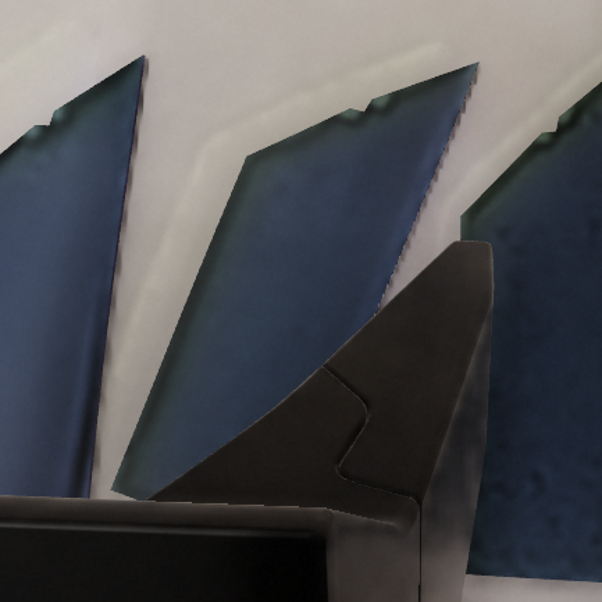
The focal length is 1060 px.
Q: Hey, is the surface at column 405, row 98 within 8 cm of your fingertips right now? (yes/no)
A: yes
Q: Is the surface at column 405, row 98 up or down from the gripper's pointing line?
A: up
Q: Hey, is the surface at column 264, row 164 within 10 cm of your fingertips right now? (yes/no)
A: yes
